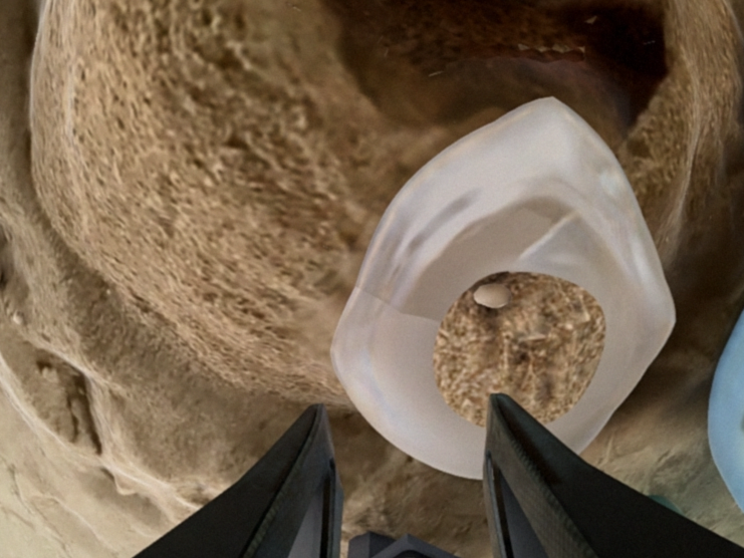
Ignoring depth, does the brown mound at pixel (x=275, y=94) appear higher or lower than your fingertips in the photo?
higher
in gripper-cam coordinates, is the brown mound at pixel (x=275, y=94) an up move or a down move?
up
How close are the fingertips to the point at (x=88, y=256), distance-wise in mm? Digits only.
363
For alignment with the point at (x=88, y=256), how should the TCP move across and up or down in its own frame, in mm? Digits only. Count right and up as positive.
(-269, -56)
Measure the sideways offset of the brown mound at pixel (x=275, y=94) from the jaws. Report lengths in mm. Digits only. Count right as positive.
-47
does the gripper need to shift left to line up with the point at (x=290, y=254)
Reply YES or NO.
YES
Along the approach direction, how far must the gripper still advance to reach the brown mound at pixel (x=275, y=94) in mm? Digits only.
109
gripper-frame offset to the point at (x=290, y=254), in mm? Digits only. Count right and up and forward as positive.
(-56, -22, 147)
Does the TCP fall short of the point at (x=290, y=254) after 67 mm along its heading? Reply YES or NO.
YES
